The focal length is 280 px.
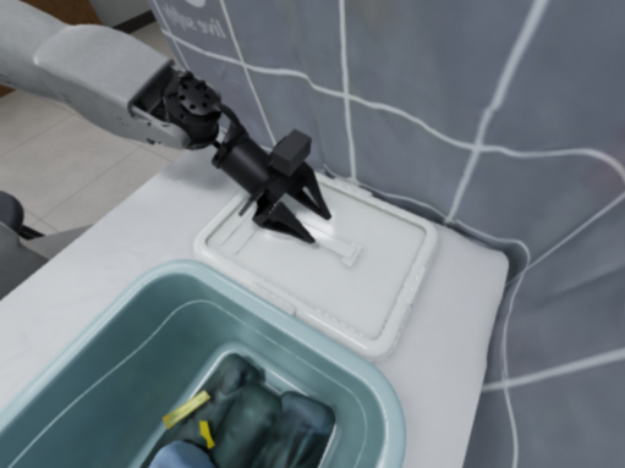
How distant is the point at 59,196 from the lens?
4.972 ft

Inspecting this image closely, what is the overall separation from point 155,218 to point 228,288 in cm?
33.3

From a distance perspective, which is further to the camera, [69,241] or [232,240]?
[69,241]

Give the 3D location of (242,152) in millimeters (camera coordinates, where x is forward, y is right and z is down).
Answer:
(352, -83, -100)

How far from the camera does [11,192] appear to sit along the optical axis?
154.1 cm

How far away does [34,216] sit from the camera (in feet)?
4.752

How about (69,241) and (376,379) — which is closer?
(376,379)

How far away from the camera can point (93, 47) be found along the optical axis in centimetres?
33.4

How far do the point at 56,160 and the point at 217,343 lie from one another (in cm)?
191.8

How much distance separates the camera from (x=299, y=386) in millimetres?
333

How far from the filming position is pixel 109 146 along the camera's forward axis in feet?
5.619

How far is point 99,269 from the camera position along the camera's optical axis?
0.433m

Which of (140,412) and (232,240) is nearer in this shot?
(140,412)

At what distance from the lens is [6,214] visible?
2.821 ft

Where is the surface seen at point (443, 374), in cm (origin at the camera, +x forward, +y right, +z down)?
(33.4, 16.1, 17.1)

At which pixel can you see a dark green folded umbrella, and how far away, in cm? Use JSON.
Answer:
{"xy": [300, 457], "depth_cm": 25.8}

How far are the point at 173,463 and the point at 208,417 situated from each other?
0.052 metres

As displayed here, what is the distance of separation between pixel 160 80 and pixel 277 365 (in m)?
0.403
